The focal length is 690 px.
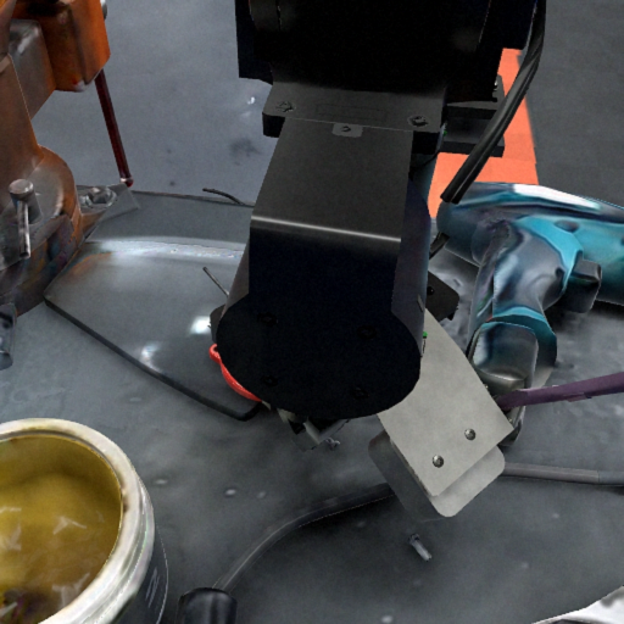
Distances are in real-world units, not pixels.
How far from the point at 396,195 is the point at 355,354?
44 millimetres

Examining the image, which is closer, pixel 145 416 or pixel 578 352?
pixel 145 416

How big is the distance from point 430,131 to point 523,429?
0.26 metres

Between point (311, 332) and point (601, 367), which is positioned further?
point (601, 367)

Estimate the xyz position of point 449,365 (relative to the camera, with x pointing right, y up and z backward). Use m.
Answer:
(0.058, -0.023, -0.292)

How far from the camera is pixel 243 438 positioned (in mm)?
393

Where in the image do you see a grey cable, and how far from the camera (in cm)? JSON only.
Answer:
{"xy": [321, 508], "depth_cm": 35.2}

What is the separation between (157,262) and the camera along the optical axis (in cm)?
47.9

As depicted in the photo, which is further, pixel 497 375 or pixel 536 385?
pixel 536 385

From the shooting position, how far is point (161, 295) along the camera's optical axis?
456mm

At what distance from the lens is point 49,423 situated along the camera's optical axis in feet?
1.00

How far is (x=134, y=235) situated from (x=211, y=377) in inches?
5.76

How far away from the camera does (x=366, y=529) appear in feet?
1.17

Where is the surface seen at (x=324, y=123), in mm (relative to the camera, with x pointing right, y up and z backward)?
(4, 52, -189)

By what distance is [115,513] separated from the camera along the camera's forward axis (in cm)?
31.7

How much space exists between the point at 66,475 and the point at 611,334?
0.35 meters

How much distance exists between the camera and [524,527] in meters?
0.36

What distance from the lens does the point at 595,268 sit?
430mm
